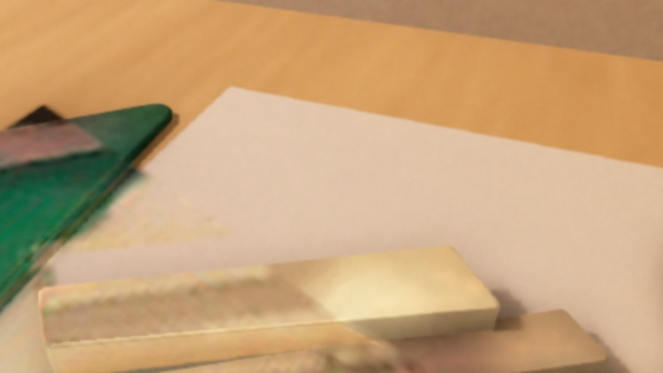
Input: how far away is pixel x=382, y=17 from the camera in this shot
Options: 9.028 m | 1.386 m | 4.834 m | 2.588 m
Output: 1.386 m
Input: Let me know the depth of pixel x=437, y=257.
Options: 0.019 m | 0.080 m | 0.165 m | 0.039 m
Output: 0.165 m
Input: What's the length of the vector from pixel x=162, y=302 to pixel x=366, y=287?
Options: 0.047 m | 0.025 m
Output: 0.047 m
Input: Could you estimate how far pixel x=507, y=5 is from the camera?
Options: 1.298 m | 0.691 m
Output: 1.298 m
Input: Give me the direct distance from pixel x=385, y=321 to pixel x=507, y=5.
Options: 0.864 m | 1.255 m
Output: 1.255 m
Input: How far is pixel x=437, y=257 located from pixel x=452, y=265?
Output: 0.004 m
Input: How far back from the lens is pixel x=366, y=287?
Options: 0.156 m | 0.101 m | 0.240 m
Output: 0.156 m
